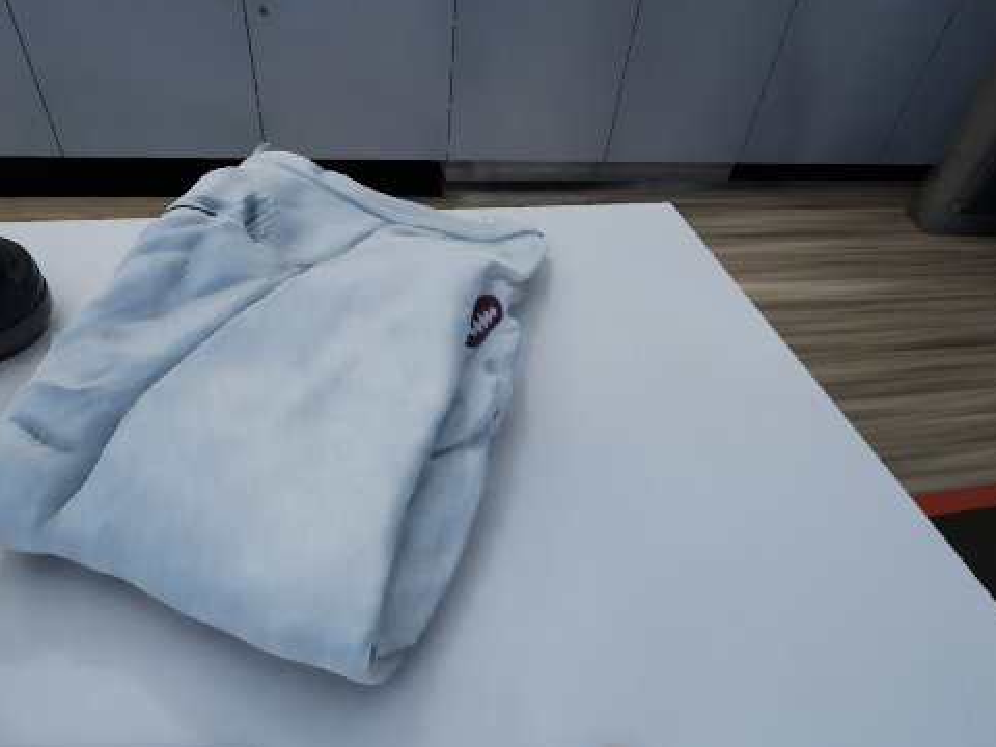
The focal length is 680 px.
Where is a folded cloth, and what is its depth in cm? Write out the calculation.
Position in the image: (185, 413)
Endpoints: (77, 313), (487, 472)
Size in the image = √((487 - 77)² + (472 - 313)²) = 440 px
Real size ≈ 16.9 cm
Distance = focal length · real size / size in the image = 680 · 16.9 / 440 = 26.1 cm
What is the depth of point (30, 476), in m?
0.23
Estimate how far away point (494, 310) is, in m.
0.33
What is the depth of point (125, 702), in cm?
23.2
